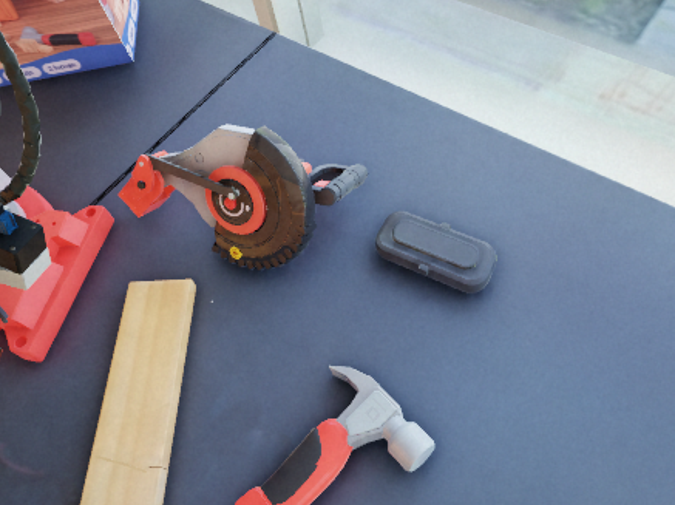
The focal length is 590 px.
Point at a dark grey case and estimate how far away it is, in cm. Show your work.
Location: (462, 269)
Opposite edges: (381, 226), (492, 273)
Size in pixels = sqrt((492 - 381)**2 + (273 - 226)**2) = 121 px
Real size ~ 11.1 cm
Depth = focal length * real size / size in pixels = 590 * 11.1 / 121 = 54.1 cm
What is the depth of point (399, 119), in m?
0.66
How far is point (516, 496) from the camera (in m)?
0.44
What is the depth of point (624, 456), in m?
0.45
